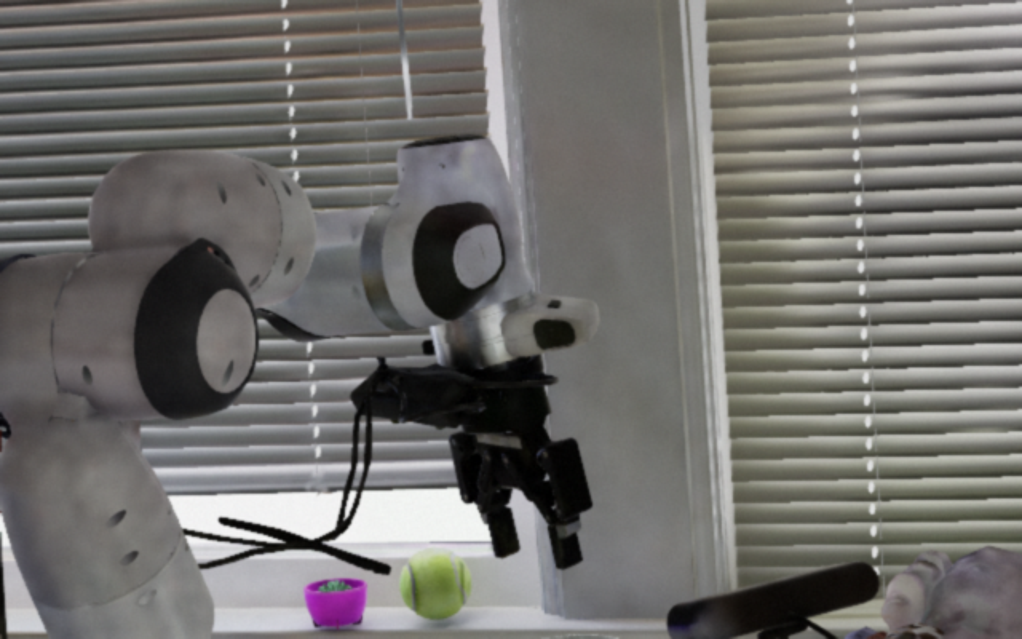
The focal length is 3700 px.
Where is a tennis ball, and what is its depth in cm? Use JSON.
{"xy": [438, 596], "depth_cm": 324.9}
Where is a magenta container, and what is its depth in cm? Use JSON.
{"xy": [352, 606], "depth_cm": 326.3}
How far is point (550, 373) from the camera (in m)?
3.218
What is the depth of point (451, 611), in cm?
326.3
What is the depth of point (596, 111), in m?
3.170
